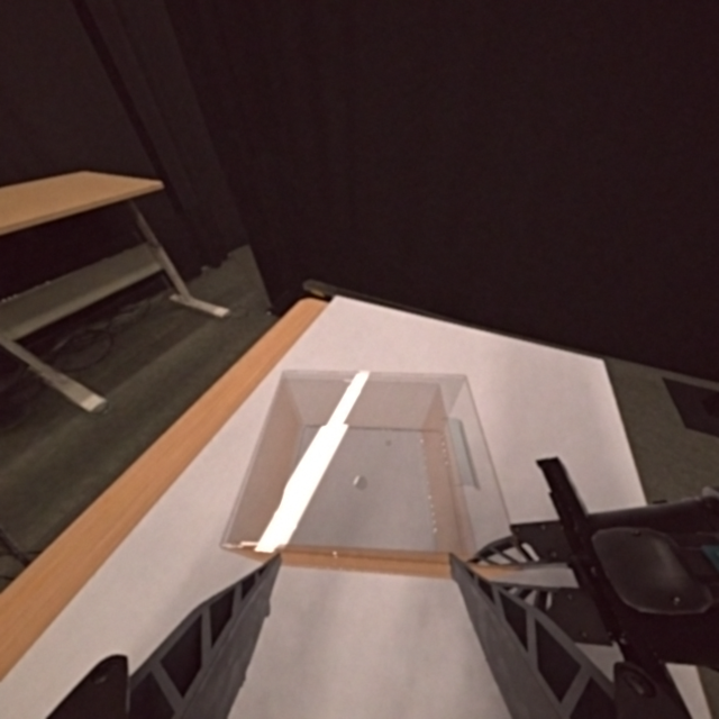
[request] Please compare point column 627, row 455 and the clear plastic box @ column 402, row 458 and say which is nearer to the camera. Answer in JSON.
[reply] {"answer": "clear plastic box @ column 402, row 458"}
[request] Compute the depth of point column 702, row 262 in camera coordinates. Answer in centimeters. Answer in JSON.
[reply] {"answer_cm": 91.8}
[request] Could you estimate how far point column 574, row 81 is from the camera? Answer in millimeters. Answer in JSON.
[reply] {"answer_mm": 776}
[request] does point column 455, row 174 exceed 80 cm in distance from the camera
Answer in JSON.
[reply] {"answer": true}
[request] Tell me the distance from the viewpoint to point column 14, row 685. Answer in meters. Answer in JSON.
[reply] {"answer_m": 0.196}
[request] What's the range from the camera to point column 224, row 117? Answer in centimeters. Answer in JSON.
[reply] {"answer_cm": 107.6}
